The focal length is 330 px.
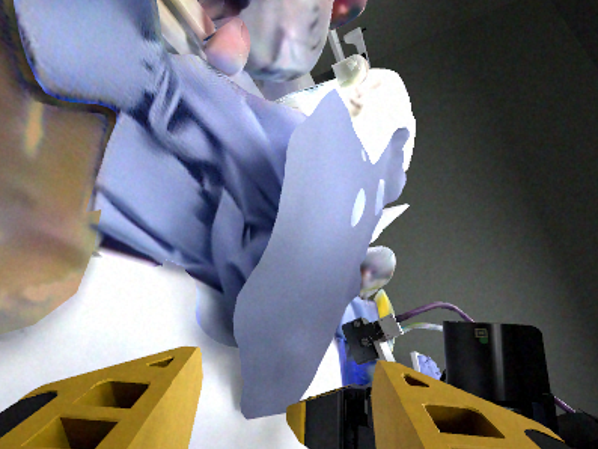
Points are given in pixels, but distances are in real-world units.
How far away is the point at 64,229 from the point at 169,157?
0.419 ft

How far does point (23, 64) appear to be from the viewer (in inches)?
7.50

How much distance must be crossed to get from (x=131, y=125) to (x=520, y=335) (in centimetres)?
35.8

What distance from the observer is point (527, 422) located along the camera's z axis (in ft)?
0.21

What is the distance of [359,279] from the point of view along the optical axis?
0.51 metres

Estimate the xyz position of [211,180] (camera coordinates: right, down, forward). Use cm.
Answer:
(-8.8, -4.4, 32.4)

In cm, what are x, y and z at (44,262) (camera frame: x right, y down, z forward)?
(-13.8, 2.1, 17.0)

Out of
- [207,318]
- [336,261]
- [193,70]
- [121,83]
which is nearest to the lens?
[121,83]

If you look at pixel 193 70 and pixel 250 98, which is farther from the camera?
pixel 250 98

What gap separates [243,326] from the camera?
282 millimetres

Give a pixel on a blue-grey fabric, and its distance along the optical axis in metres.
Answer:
[314,247], 0.368 metres

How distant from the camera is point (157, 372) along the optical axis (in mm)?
71

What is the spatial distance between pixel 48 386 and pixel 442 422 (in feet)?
0.26

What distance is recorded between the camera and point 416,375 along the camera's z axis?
0.08m

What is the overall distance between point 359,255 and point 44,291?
0.41 meters

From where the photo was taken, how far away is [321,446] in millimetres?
290

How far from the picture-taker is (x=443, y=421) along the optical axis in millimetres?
69

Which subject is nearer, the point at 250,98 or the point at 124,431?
the point at 124,431
